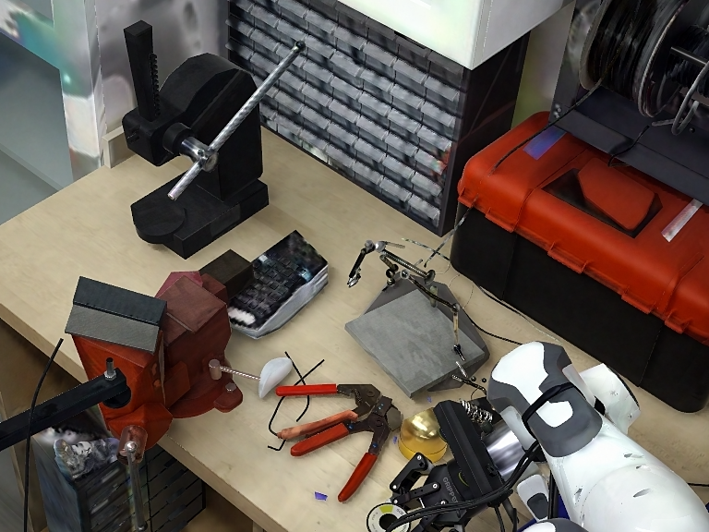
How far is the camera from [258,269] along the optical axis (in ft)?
5.820

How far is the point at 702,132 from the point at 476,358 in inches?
18.28

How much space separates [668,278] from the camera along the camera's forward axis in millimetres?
1578

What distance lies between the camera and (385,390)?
167.0cm

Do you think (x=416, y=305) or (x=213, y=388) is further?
(x=416, y=305)

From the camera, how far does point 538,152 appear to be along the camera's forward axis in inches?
68.56

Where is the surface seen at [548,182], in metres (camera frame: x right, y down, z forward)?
(0.283, -0.122, 1.697)

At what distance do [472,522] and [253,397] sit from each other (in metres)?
0.353

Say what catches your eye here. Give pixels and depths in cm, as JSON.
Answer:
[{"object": "red handled pliers", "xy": [380, 410], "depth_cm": 162.6}, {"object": "white curved shell", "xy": [278, 368], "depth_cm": 164.5}, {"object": "grey rectangular slab", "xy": [405, 349], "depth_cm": 167.8}, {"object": "red bench vise", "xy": [105, 318], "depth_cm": 151.2}]

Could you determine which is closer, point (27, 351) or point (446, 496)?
point (446, 496)

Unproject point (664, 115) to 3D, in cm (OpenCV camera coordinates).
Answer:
(45.5, -22.1, 171.3)

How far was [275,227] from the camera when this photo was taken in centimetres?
190.2

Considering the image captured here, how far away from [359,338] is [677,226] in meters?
0.478

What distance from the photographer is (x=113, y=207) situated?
1.908 metres

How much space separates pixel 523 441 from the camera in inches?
50.50

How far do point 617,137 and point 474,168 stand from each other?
219 mm

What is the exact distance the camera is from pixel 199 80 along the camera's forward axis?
1.671 meters

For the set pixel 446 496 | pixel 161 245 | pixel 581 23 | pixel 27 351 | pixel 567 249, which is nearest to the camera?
pixel 446 496
